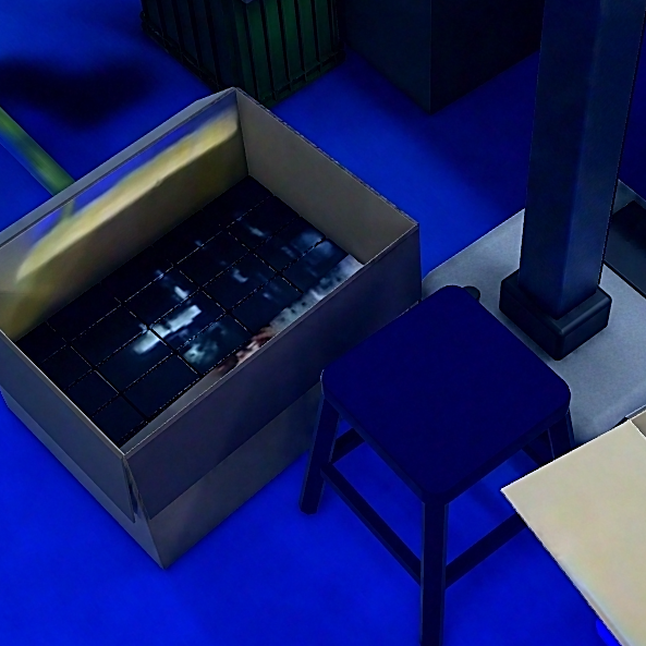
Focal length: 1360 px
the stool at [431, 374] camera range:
2.1 m
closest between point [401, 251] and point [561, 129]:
point [561, 129]
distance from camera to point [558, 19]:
1.9 m
